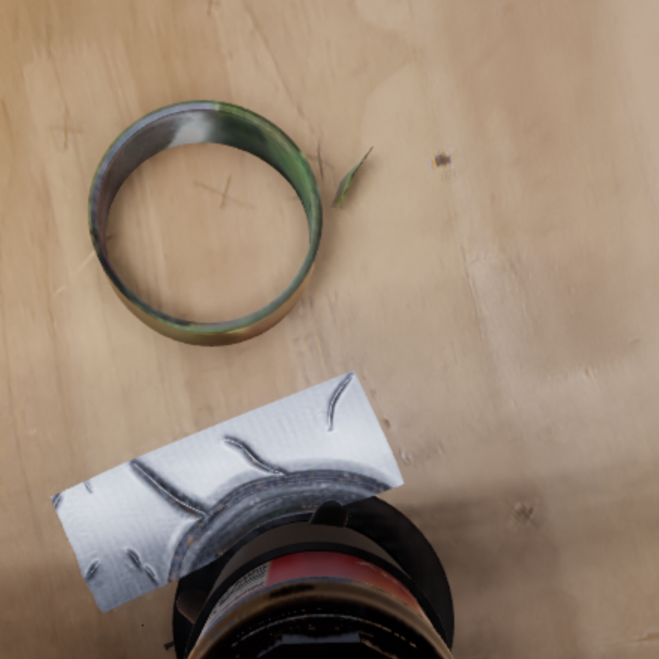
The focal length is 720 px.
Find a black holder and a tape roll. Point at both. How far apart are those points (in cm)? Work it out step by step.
Black holder: pixel (380, 528), depth ≈ 26.8 cm
Tape roll: pixel (197, 126), depth ≈ 26.5 cm
Offset across the image ≈ 16.2 cm
Depth offset = 26.8 - 26.5 = 0.3 cm
Distance = sqrt(offset across the image^2 + depth offset^2) = sqrt(16.2^2 + 0.3^2) = 16.2 cm
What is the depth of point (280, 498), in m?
0.269
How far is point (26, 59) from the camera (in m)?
0.277
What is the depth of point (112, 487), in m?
0.274
